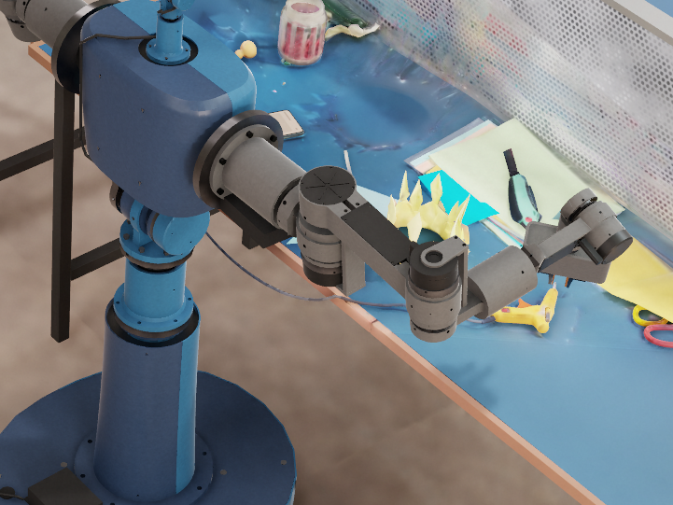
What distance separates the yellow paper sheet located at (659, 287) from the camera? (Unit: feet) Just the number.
11.6

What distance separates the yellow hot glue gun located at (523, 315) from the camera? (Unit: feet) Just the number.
11.3

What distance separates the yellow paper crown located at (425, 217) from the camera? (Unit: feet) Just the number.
11.8

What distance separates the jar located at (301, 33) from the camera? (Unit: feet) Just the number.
12.8

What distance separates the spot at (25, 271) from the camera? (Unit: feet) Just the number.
15.0

